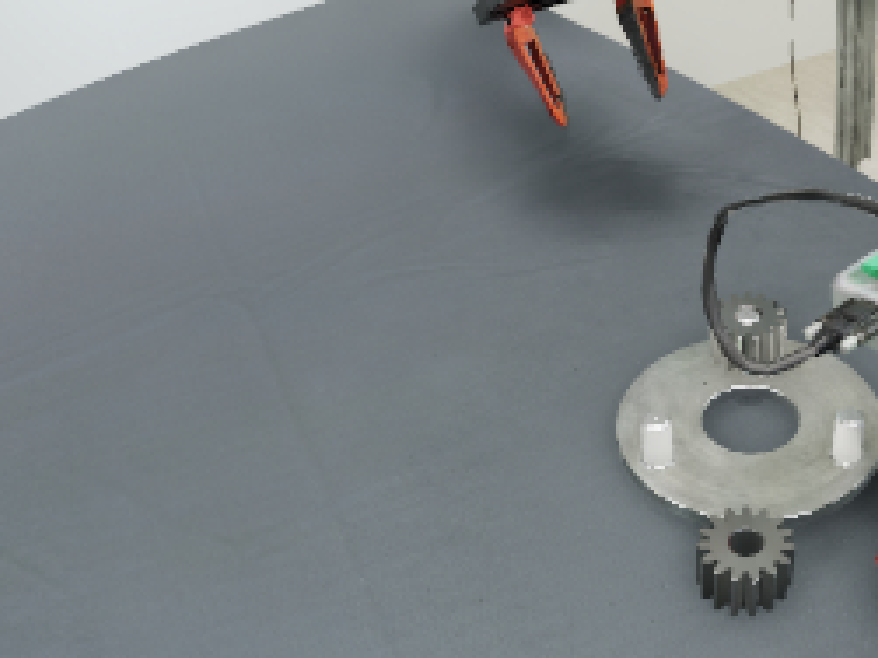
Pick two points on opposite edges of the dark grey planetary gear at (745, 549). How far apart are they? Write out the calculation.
Real size ≈ 4.4 cm
Opposite edges: (745, 507), (745, 609)
Size in the image = 609 - 507 = 102 px
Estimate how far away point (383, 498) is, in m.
0.486
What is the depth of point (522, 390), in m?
0.530
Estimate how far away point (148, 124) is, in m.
1.011
